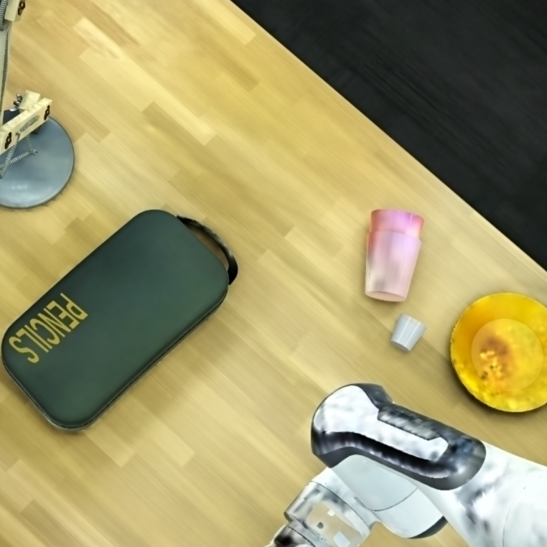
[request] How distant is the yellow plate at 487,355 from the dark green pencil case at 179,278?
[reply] 0.45 m or so.
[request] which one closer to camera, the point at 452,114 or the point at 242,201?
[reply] That would be the point at 242,201.
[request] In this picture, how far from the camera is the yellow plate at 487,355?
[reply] Around 1.76 m.
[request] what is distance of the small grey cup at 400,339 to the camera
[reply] Somewhere near 1.72 m.
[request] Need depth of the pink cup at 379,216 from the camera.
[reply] About 1.74 m.
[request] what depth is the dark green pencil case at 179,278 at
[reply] Somewhere near 1.66 m.
